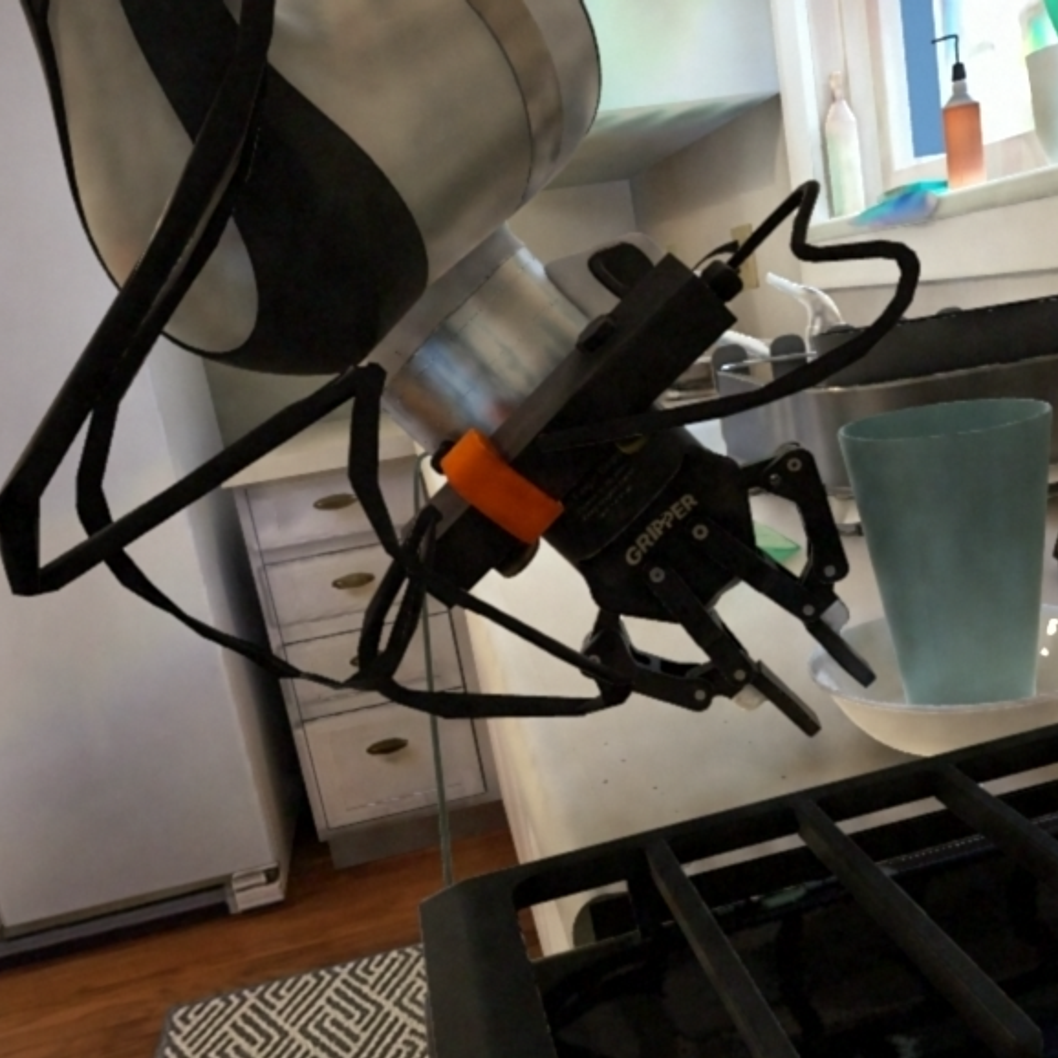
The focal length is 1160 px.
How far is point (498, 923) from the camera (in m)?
0.335
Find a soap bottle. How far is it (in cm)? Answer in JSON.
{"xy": [960, 121], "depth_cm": 134.3}
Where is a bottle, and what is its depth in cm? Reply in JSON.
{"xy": [835, 129], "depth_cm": 166.8}
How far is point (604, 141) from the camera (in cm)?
212.1
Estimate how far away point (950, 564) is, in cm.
46.6
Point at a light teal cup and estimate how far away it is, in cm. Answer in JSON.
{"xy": [956, 582], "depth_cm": 46.8}
